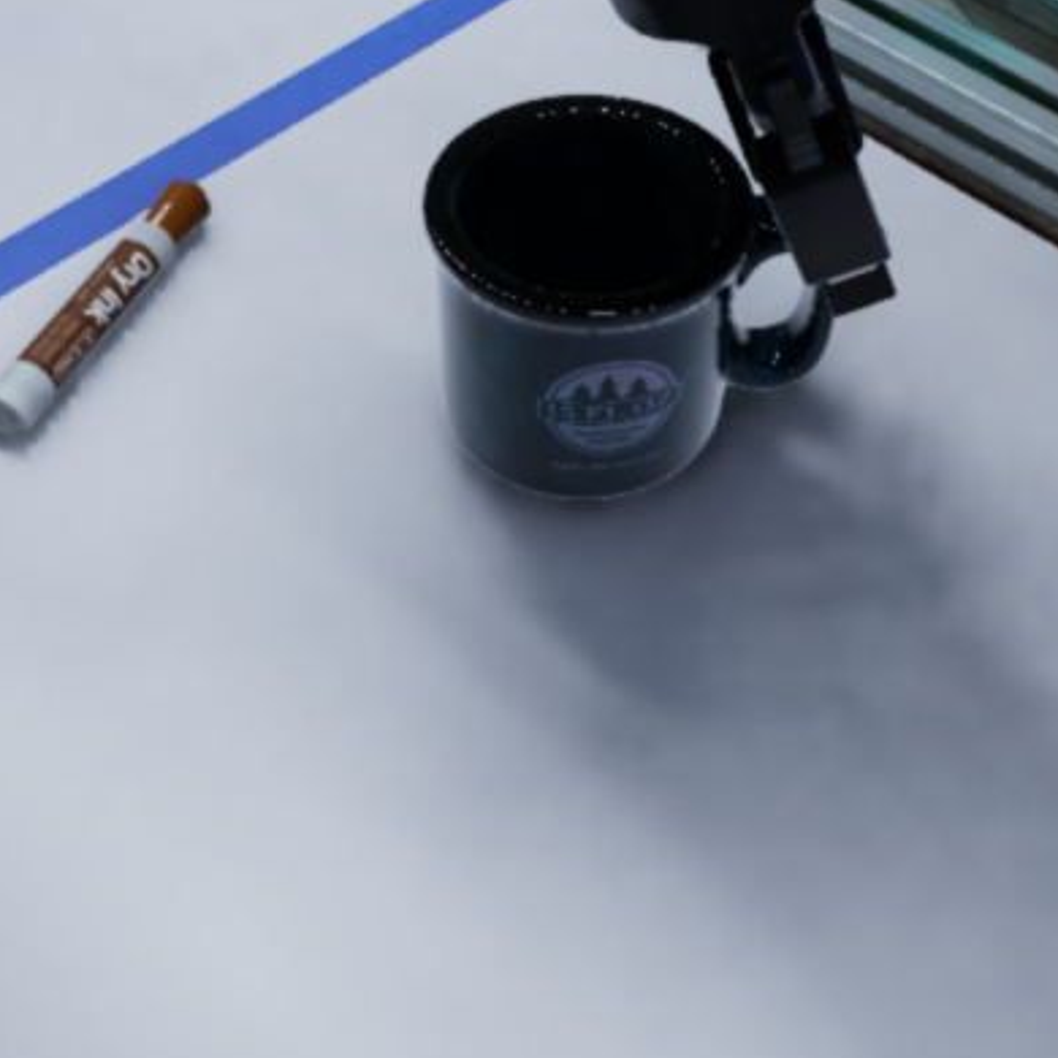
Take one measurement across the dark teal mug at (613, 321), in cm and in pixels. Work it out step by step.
Real size ≈ 13.0 cm
Edges: (487, 116), (696, 455)
Size in pixels = sqrt((696 - 487)^2 + (455 - 116)^2) = 398 px
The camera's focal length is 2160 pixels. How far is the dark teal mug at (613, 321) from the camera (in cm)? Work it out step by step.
Depth = focal length * real size / size in pixels = 2160 * 13.0 / 398 = 70.6 cm
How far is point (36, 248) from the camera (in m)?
0.772
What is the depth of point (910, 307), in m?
0.784
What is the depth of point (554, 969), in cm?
58.5
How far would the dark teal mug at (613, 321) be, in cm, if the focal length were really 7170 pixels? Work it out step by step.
Depth = focal length * real size / size in pixels = 7170 * 13.0 / 398 = 234.2 cm
